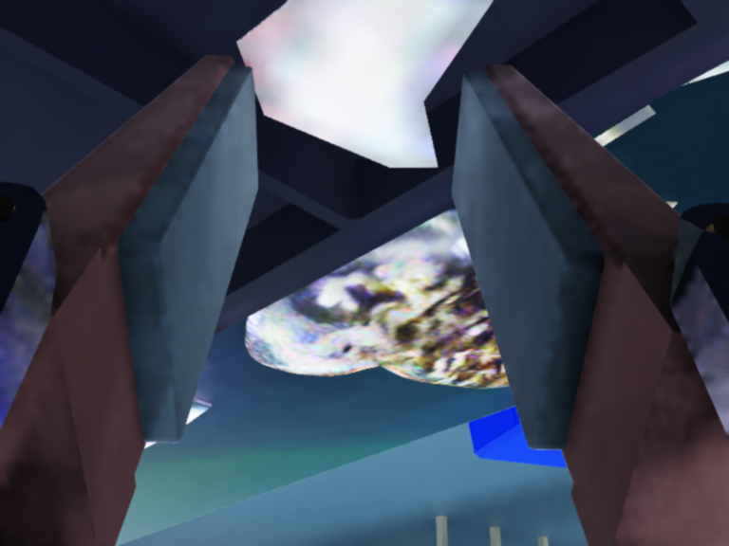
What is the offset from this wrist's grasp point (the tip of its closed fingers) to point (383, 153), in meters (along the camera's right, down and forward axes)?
(0.004, 0.001, 0.010)

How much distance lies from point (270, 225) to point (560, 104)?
9.5 cm

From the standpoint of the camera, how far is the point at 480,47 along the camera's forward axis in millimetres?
161

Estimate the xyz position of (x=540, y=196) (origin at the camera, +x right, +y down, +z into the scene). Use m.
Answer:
(0.015, -0.007, 0.065)

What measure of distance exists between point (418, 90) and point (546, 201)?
4.9 centimetres

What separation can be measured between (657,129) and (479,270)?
0.429ft

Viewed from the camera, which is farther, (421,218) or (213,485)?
(213,485)

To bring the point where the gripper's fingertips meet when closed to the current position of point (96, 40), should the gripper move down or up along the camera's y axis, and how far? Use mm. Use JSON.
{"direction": "up", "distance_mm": 26}

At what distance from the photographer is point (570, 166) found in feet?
0.228

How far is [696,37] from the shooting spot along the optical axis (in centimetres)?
13.6

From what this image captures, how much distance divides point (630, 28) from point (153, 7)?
0.096 metres

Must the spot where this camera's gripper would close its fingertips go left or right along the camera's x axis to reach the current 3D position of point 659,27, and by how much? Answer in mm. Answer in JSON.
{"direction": "right", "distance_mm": 56}

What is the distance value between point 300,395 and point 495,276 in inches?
11.73

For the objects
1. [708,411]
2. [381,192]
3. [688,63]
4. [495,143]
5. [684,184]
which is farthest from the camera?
[684,184]

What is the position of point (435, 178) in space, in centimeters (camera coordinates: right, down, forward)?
(1.7, -2.2, 17.2)

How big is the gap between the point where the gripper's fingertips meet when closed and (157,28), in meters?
0.071

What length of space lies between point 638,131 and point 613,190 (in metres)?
0.146

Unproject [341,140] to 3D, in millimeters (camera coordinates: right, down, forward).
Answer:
(-4, -21, 117)

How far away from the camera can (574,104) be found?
151mm

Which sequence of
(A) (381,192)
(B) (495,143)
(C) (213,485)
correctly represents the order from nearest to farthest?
1. (B) (495,143)
2. (A) (381,192)
3. (C) (213,485)

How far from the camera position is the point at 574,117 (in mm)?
154

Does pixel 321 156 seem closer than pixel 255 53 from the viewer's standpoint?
No

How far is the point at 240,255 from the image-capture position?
0.730 ft

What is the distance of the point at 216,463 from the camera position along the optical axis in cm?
47.2

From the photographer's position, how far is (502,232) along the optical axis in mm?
77

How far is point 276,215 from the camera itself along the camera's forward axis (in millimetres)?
214
